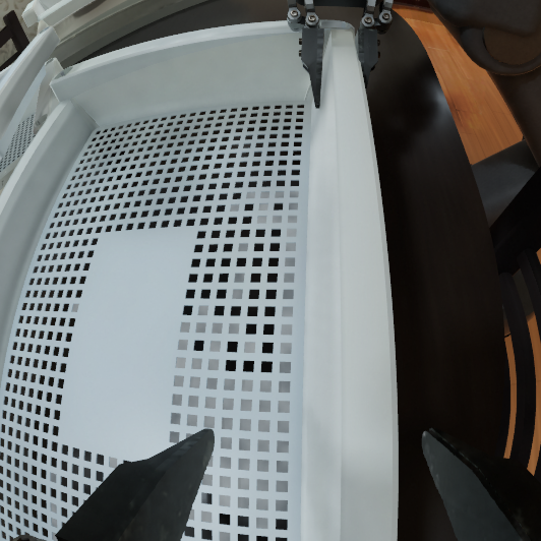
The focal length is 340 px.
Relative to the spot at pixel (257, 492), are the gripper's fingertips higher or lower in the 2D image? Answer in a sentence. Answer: In the 2D image, the gripper's fingertips appear higher than the spot at pixel (257, 492).
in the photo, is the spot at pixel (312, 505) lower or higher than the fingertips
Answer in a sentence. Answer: In the photo, the spot at pixel (312, 505) appears lower than the fingertips.
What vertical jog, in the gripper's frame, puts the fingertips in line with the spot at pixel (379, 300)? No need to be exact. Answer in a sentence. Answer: The gripper should go 0.04 m up.
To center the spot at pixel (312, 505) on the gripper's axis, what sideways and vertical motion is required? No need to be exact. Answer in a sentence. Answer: Translate 0.00 m left and 0.05 m down.
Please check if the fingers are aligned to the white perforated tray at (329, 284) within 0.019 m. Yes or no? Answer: no
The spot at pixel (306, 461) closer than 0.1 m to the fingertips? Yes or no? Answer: yes
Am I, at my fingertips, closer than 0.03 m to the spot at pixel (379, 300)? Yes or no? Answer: no
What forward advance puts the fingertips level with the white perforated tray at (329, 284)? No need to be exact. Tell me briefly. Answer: Approx. 0.04 m.
